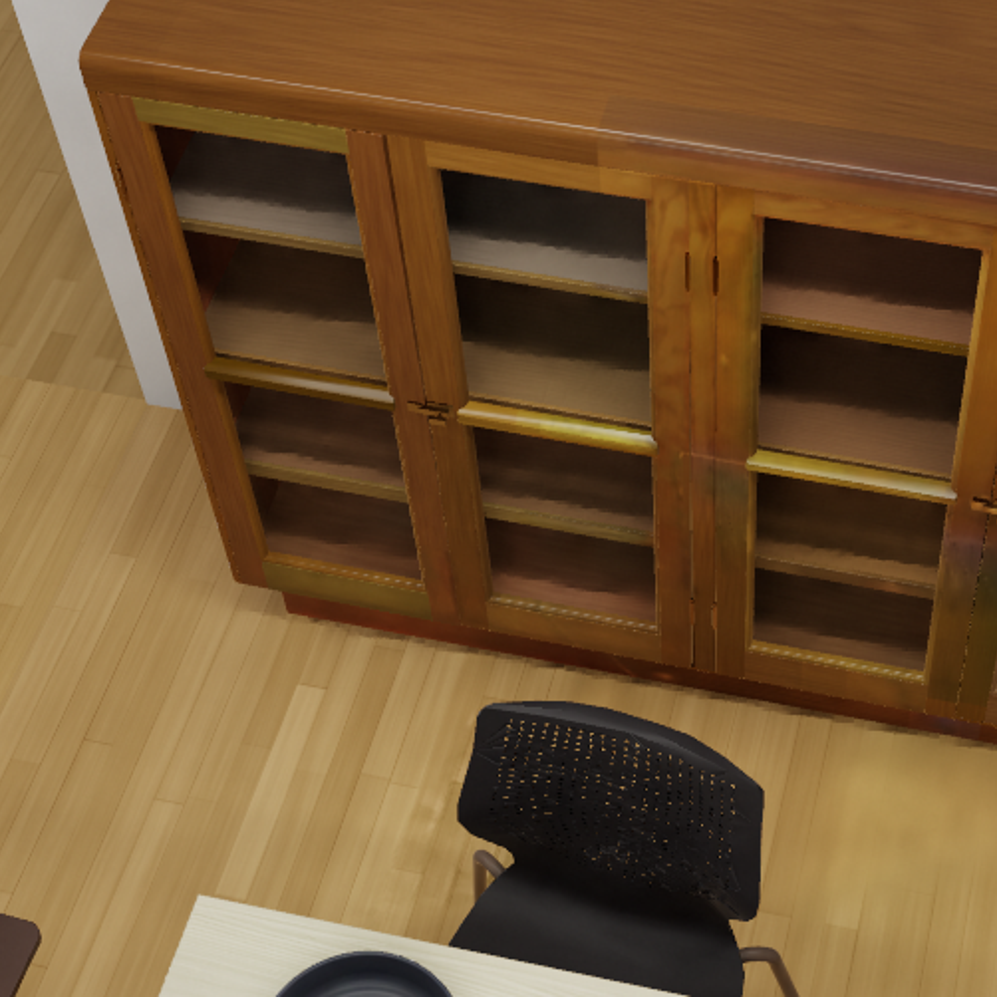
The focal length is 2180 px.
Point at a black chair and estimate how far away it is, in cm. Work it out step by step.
Pixel: (684, 898)
Edges: (456, 812), (760, 875)
Size in pixels = √((760 - 456)² + (875 - 812)²) = 310 px
Real size ≈ 45.3 cm
Distance from the camera = focal length · real size / size in pixels = 2180 · 45.3 / 310 = 318.6 cm
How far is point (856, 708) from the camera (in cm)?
393.9
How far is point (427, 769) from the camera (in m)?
3.937
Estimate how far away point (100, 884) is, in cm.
381.7
